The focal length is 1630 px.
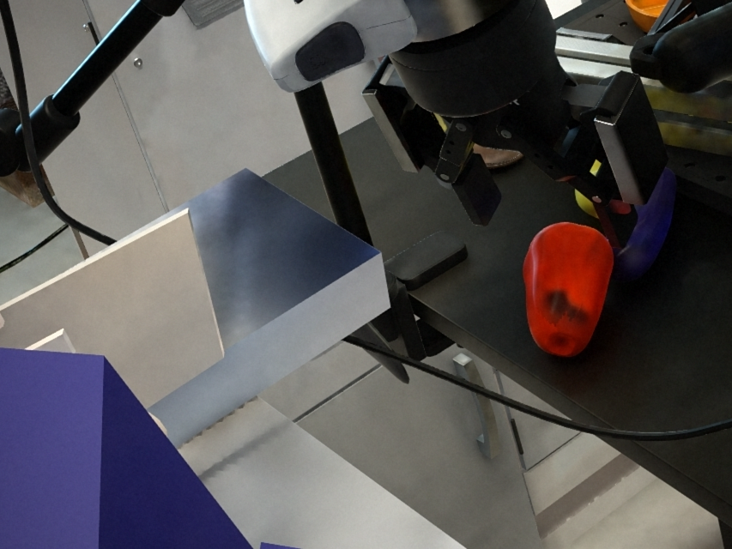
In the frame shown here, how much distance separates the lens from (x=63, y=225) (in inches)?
107.15

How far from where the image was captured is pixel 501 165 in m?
1.009

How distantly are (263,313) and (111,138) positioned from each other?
0.713 metres

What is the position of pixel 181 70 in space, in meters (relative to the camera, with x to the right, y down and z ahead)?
(-0.147, -0.162, 1.297)

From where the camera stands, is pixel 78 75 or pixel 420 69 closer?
pixel 420 69

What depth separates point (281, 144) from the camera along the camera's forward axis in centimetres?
137.3

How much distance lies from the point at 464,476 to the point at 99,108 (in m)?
0.539

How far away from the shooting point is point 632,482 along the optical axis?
179.1cm

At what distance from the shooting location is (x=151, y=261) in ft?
1.956

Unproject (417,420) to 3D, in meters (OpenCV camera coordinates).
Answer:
(0.049, 0.140, 1.561)

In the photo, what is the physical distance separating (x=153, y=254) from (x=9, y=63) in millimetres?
953

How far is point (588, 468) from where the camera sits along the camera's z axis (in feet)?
5.677

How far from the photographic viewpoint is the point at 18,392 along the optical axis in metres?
0.326

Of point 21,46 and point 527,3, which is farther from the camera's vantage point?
point 21,46

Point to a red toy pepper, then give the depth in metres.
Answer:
[558,292], 0.823 metres

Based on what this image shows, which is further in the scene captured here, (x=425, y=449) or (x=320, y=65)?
(x=425, y=449)

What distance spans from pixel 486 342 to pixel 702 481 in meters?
0.169

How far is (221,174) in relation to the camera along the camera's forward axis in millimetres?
1349
